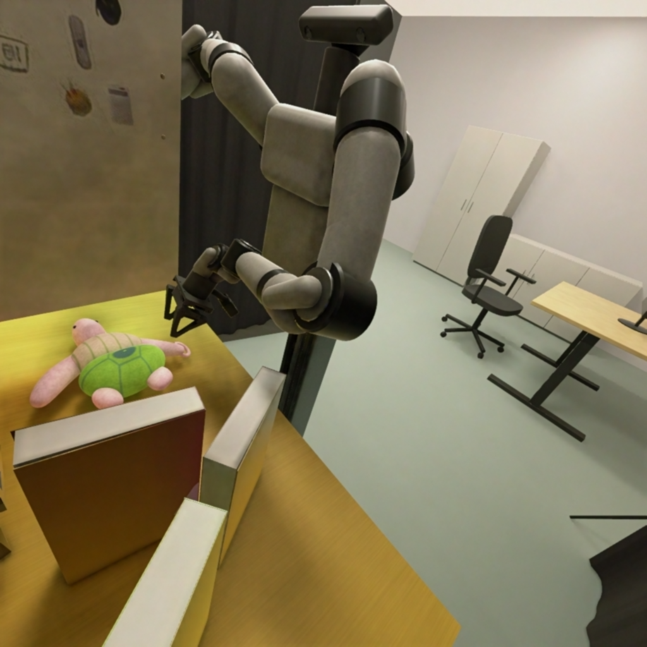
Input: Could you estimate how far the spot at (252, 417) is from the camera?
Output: 365 mm
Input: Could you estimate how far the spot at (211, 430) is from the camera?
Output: 634 mm
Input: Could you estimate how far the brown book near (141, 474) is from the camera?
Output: 354 mm
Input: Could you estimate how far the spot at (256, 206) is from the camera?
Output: 1731 mm
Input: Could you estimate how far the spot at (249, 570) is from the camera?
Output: 458 mm
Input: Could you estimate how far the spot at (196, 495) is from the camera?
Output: 452 mm
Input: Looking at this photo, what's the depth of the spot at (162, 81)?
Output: 551 mm
